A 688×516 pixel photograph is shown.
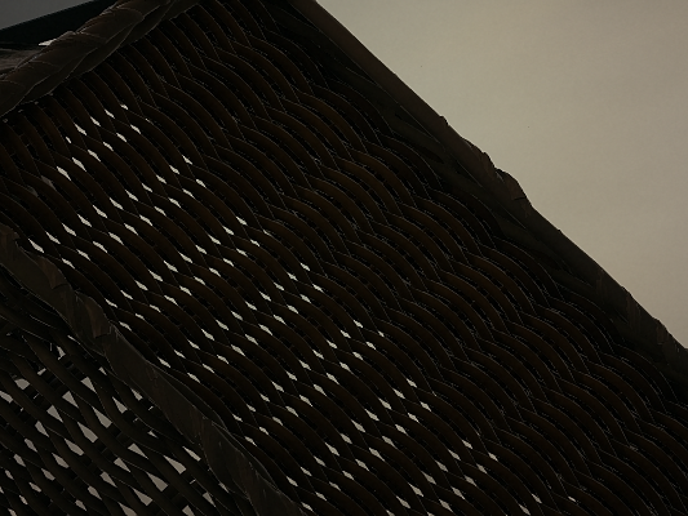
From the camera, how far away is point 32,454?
66.5 cm

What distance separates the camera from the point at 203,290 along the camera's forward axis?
0.672m

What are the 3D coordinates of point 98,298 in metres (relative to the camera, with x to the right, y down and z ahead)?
(-0.058, 0.010, 0.656)

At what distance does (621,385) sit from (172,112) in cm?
13.6

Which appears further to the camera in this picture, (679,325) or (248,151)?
(679,325)

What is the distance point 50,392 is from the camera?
65.4cm

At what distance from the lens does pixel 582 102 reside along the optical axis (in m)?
1.339

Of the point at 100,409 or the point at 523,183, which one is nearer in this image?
the point at 100,409

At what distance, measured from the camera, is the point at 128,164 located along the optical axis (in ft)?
2.266

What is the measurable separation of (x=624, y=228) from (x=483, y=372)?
494mm

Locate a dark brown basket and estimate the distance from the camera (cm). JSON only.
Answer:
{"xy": [500, 367], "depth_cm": 70.0}

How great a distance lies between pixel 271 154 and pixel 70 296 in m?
0.091

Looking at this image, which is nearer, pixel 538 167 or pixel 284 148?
pixel 284 148

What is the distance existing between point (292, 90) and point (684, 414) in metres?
0.133

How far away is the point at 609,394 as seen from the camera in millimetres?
712

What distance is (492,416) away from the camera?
0.692 meters

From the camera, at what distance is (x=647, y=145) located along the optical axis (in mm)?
1264

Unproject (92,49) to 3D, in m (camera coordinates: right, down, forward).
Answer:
(-0.063, -0.052, 0.694)
